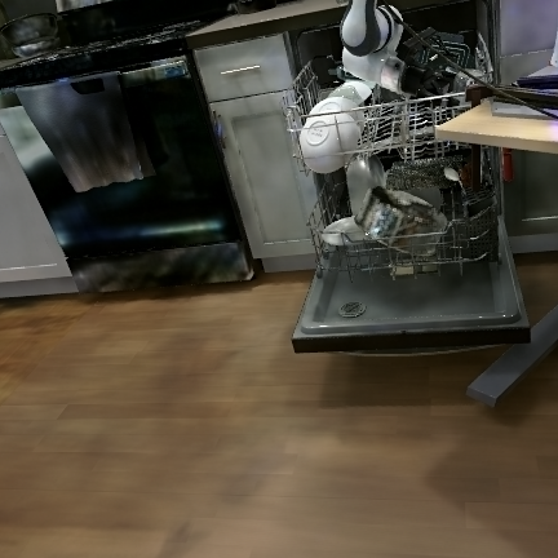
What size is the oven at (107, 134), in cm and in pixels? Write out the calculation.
Physical size ≈ 67.3 cm
Edges: (95, 71), (129, 250)
Size in pixels = √((129 − 95)² + (250 − 71)²) = 182 px
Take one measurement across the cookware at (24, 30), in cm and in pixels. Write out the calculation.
Physical size ≈ 21.3 cm
Edges: (2, 36), (56, 22)
Size in pixels = √((56 − 2)² + (36 − 22)²) = 56 px
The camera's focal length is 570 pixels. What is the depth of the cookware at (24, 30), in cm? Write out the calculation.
Depth = focal length × physical size ÷ size in pixels = 570 × 21.3 ÷ 56 = 216.8 cm
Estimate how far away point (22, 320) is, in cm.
233.3
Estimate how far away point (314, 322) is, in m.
1.515
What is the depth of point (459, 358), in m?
1.618
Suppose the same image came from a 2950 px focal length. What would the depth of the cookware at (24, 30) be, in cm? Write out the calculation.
Depth = focal length × physical size ÷ size in pixels = 2950 × 21.3 ÷ 56 = 1122.1 cm
